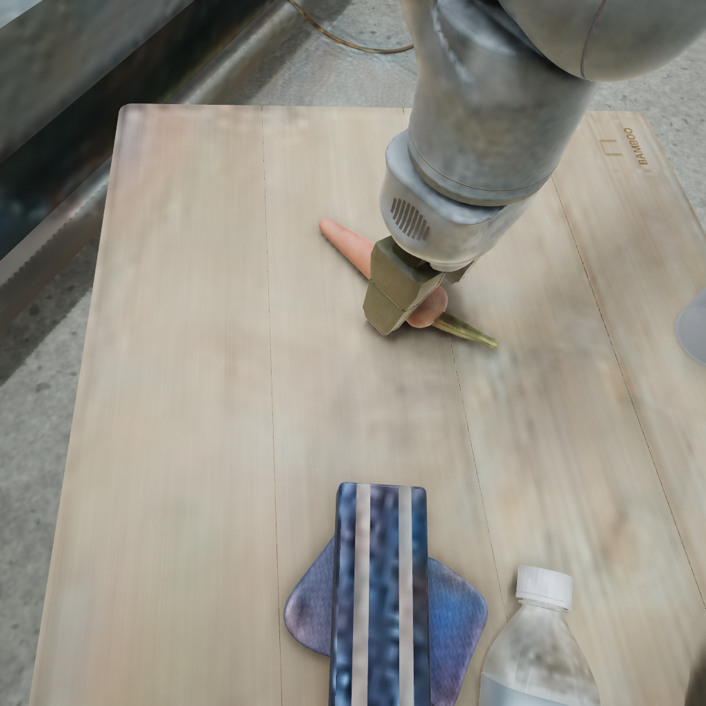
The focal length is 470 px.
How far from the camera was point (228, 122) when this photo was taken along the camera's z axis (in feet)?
1.614

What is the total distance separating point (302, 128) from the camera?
49.8 cm

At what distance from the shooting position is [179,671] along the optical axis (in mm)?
294

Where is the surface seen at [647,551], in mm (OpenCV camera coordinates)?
(218, 147, 351)

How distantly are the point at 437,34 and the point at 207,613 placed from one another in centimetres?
34.5

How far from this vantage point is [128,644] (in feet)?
0.977

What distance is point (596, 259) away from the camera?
0.461m

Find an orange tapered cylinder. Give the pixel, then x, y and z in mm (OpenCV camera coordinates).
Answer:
[425, 312], at (58, -32, 380)

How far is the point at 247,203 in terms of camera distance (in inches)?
17.73

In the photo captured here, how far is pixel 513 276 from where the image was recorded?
1.455ft

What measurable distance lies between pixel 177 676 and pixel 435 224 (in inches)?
12.33

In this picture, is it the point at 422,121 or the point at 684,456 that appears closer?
the point at 422,121

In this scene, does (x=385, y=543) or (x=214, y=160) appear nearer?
(x=385, y=543)

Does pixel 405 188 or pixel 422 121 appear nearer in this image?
pixel 422 121

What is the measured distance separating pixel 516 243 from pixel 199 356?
31.2 centimetres

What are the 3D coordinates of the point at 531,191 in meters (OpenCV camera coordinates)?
(0.092, -0.083, 0.244)

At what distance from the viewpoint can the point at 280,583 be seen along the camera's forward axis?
32.0 cm

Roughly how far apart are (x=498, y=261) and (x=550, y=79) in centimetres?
27.5
